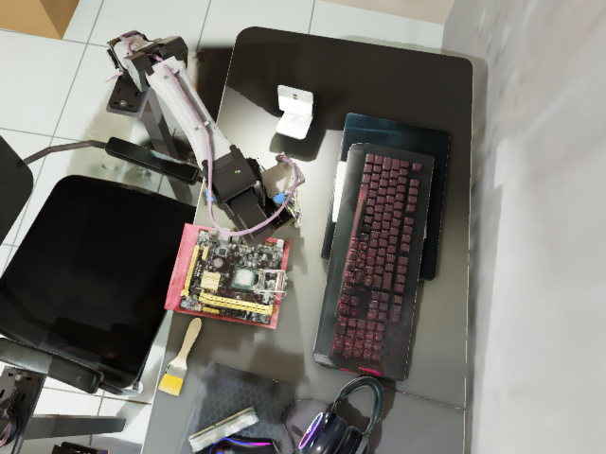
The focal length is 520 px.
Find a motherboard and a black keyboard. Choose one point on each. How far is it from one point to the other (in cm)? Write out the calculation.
Motherboard: pixel (207, 265), depth: about 109.4 cm
Black keyboard: pixel (359, 311), depth: about 104.7 cm
Gap across the image: about 32.7 cm
Depth gap = 109.4 - 104.7 = 4.7 cm
Distance = sqrt(gap across the image^2 + depth gap^2) = sqrt(32.7^2 + 4.7^2) = 33.0 cm
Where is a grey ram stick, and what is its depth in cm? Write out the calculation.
Pixel: (212, 432)
Edge pixels: (191, 445), (255, 413)
Size in pixels = sqrt((255 - 191)^2 + (445 - 413)^2) = 72 px
Actual size: about 13.1 cm
Depth = focal length * actual size / size in pixels = 520 * 13.1 / 72 = 94.6 cm
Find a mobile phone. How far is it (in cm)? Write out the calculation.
Pixel: (289, 101)
Edge pixels: (278, 96), (312, 105)
Size in pixels = sqrt((312 - 278)^2 + (105 - 96)^2) = 35 px
Actual size: about 7.4 cm
Depth = focal length * actual size / size in pixels = 520 * 7.4 / 35 = 109.9 cm
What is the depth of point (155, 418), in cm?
99.0
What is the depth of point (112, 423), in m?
1.542
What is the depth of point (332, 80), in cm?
128.2
